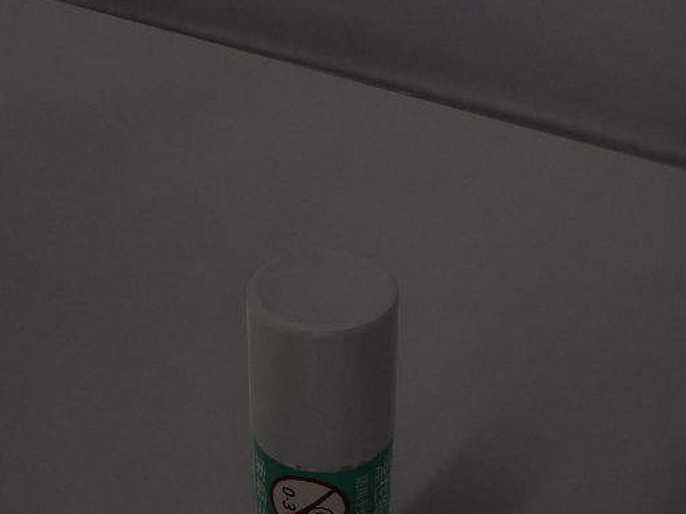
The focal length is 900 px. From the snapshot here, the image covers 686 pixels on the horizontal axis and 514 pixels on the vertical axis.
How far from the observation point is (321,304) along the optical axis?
11.0 centimetres

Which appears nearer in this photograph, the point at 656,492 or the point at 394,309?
the point at 394,309

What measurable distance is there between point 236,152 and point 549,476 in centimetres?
18.4

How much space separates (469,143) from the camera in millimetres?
346

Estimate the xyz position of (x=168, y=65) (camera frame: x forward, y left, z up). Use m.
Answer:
(0.420, 0.082, 0.090)

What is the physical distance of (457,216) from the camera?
11.66 inches

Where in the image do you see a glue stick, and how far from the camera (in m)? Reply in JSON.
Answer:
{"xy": [316, 410], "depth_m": 0.111}

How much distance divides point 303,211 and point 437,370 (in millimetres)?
90

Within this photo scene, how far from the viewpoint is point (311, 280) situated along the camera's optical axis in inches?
4.50

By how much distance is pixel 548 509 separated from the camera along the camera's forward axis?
0.626ft

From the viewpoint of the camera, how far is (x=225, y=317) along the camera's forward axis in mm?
247

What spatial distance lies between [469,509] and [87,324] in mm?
114

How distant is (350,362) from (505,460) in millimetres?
106

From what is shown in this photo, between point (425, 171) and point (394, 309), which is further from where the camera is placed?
point (425, 171)

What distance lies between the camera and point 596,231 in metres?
0.288

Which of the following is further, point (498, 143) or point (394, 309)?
point (498, 143)

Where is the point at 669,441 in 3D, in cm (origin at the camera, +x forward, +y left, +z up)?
(20.8, -7.3, -4.1)

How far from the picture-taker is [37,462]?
20.1cm
